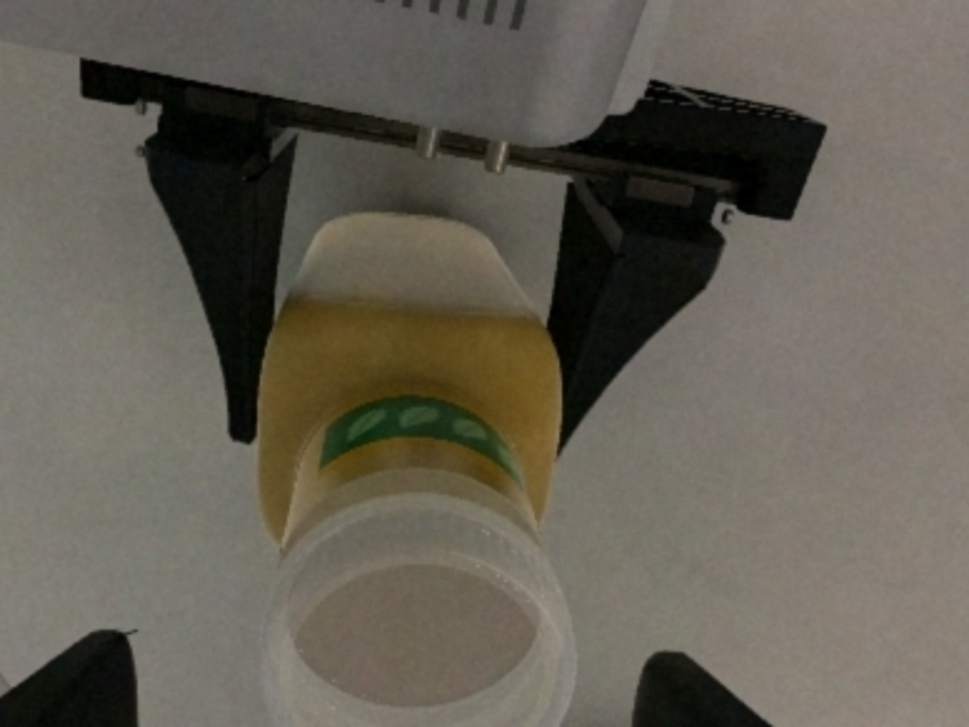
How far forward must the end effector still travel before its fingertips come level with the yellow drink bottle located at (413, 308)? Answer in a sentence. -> Depth-wise, along the approach, the yellow drink bottle located at (413, 308) lies in front of the fingers by 7.2 cm.
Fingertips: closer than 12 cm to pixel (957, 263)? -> no
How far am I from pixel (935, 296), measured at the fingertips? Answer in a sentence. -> Pixel (935, 296) lies roughly 21.7 cm from the fingertips.
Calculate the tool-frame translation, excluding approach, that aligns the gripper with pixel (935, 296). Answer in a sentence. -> To center pixel (935, 296) on the tool axis, the gripper moves 14.9 cm to the right and 2.3 cm up.
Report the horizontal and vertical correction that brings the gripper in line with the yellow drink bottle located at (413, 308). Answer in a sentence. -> The planar move that aligns the end effector with the yellow drink bottle located at (413, 308) is 0.4 cm to the right and 3.6 cm up.
